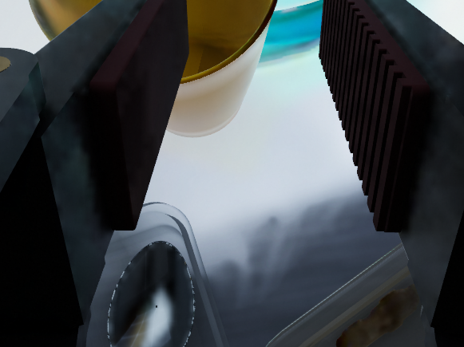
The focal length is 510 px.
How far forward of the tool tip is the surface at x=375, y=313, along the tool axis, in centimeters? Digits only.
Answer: 4.3
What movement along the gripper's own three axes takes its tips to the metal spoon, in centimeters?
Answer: 4.5 left, 14.7 down and 5.8 forward
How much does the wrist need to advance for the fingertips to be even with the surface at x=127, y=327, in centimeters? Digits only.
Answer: 4.0
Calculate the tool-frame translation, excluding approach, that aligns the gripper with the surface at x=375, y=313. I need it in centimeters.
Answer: 5.7 right and 14.9 down
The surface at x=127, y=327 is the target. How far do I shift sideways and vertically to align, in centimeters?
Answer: 5.8 left and 15.6 down
